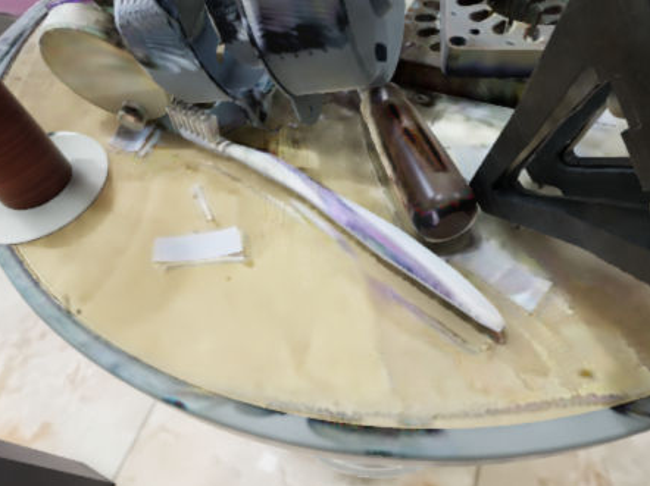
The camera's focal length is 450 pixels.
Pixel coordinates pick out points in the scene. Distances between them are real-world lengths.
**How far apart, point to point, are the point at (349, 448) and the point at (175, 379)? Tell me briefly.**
About 0.054m.

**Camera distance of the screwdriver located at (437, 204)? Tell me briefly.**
I'd say 0.133m.

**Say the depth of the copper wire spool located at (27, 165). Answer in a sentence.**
The camera is 0.158m from the copper wire spool located at (27, 165).

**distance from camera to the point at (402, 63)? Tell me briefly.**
It's 0.188m away.

